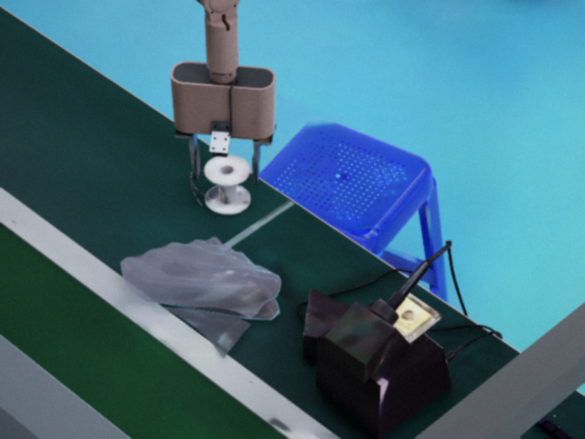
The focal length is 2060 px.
From where the picture was taken, the black soldering station located at (429, 360) is about 2.76 meters away.
From where the picture was taken, the white solder spool located at (230, 175) is about 3.09 meters away.
From where the picture was taken, the soldering iron stand located at (366, 345) is about 2.71 meters away.
From where the picture was taken, the black soldering iron located at (405, 291) is about 2.76 meters away.
From where the picture was taken, the translucent bag located at (218, 265) is about 2.98 meters away.
From where the picture was taken, pixel (100, 364) is about 2.89 meters away.
From the look of it, pixel (326, 280) is 3.02 meters from the camera.
